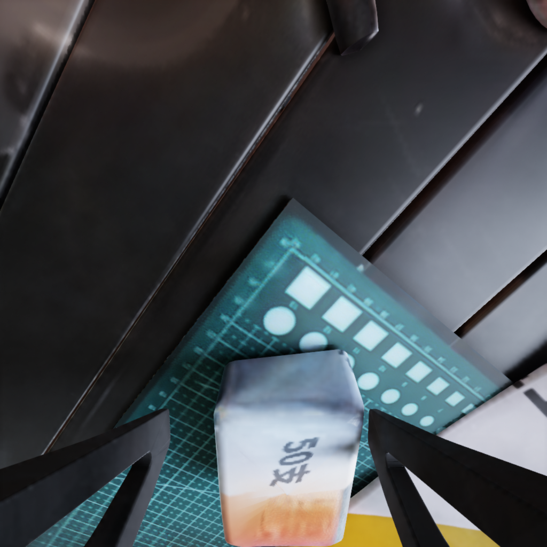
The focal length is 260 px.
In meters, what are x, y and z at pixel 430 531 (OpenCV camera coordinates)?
(0.042, 0.069, 0.068)

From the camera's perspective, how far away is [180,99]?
8.0 cm

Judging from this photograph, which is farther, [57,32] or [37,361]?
[37,361]

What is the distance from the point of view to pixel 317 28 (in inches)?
2.99

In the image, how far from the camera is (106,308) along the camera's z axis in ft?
0.336

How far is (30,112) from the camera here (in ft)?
0.261

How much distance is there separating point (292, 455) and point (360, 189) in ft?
0.319

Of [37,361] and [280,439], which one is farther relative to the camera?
[37,361]

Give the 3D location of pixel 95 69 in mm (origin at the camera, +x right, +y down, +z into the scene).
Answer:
(-53, -61, 76)

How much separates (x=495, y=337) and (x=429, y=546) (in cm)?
9.0

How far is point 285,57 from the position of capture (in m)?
0.078

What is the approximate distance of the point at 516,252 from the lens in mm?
104

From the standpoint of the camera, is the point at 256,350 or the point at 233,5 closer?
the point at 233,5

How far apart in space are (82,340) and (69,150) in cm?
7.3

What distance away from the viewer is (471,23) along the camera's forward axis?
0.254 ft

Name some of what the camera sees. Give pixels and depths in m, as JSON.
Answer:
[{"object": "white orange box", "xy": [303, 419], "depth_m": 0.086}]

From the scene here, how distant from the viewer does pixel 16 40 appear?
0.073m

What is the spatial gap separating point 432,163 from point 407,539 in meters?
0.115
